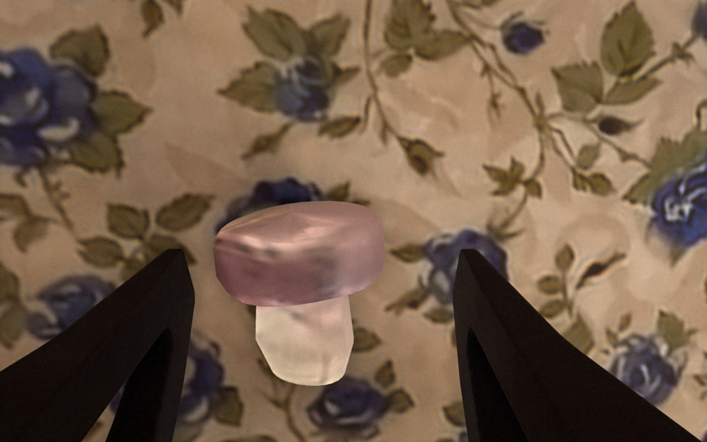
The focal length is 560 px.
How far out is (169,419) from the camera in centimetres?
9.9

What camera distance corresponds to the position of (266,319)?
11.1cm

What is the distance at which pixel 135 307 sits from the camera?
83 mm

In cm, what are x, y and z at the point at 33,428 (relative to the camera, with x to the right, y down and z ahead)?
(-3.4, 2.2, 5.9)

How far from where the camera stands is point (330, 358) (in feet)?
0.36

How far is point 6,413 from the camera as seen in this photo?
0.197ft

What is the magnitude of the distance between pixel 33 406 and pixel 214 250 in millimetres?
51

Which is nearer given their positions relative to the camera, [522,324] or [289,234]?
[522,324]

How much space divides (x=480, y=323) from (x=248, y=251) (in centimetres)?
4.2

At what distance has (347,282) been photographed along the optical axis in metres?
0.10

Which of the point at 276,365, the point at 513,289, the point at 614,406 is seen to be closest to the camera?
the point at 614,406

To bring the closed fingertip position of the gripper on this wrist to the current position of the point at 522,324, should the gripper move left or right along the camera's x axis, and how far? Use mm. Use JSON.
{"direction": "right", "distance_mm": 30}

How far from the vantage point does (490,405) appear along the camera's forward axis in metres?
0.10

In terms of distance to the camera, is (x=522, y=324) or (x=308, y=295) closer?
(x=522, y=324)

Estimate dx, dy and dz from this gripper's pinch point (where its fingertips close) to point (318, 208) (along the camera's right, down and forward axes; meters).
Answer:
(-0.001, -0.013, 0.010)

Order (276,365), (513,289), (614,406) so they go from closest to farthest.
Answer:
1. (614,406)
2. (513,289)
3. (276,365)

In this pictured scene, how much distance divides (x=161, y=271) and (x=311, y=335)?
3.1 cm

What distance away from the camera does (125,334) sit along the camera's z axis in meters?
0.08

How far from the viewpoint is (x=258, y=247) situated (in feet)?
0.33

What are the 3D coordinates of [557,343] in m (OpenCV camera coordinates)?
(0.027, 0.016, 0.073)

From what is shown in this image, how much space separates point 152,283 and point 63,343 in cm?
1.9

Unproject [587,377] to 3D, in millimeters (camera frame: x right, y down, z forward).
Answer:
(28, 19, 66)

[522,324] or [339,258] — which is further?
[339,258]

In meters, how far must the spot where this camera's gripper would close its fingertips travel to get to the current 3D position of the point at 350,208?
0.02

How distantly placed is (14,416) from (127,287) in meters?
0.03
